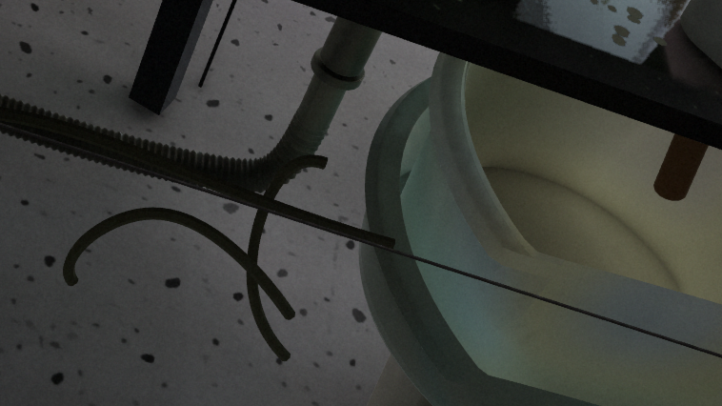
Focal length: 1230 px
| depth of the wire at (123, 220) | 0.671 metres. |
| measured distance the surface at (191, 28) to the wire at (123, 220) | 0.712 metres. |
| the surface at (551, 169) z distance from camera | 1.073 metres. |
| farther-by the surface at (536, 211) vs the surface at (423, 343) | 0.288 metres. |
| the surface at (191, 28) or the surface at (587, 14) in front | The surface at (587, 14). |
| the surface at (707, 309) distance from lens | 0.720 metres. |
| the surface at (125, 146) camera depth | 0.624 metres. |
